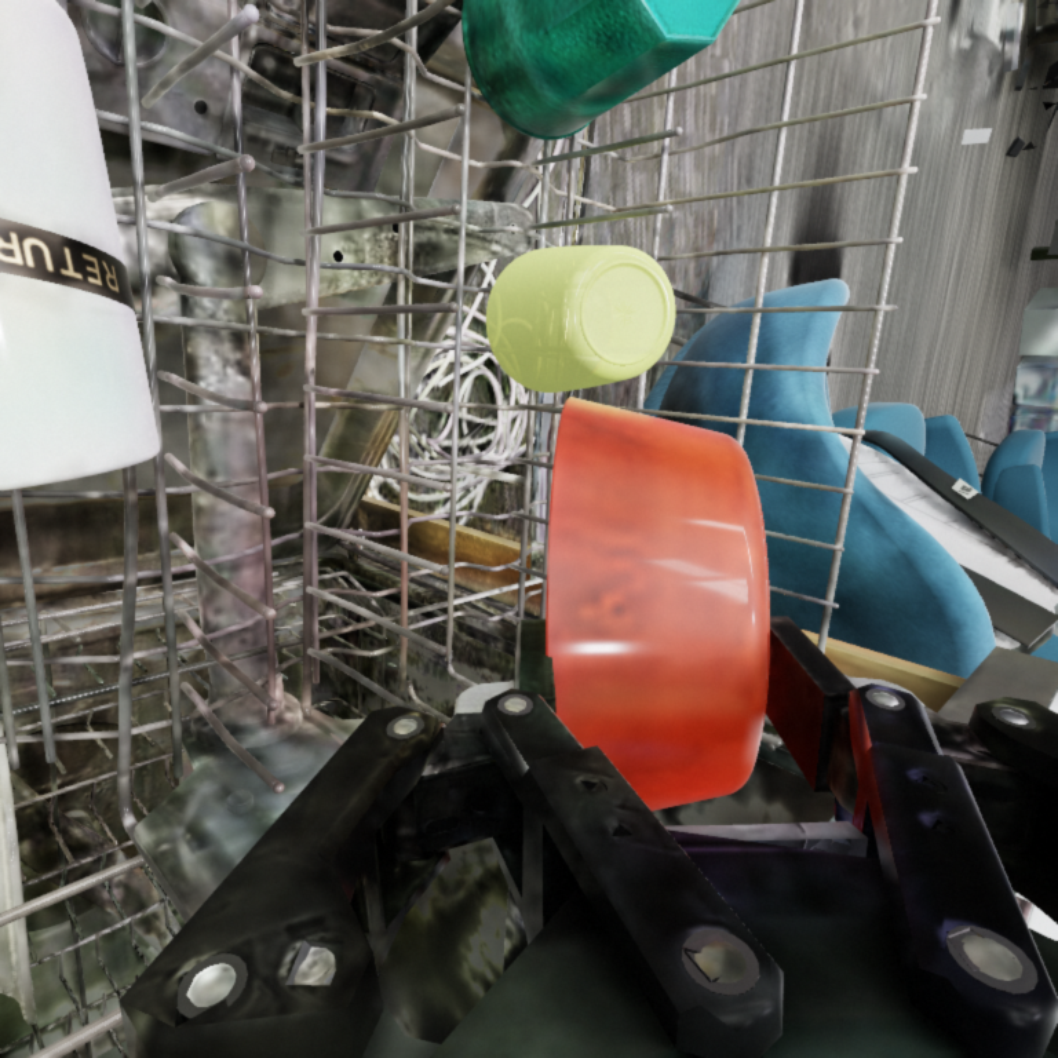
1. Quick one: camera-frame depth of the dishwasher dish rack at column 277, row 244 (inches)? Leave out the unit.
12.2
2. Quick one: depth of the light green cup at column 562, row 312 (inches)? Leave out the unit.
11.8
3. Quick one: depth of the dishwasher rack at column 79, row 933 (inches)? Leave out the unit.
21.1
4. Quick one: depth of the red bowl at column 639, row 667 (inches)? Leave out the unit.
5.7
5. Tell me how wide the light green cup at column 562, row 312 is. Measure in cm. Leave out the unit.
6.5
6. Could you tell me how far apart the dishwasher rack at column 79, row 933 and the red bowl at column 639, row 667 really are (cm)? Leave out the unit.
61.2
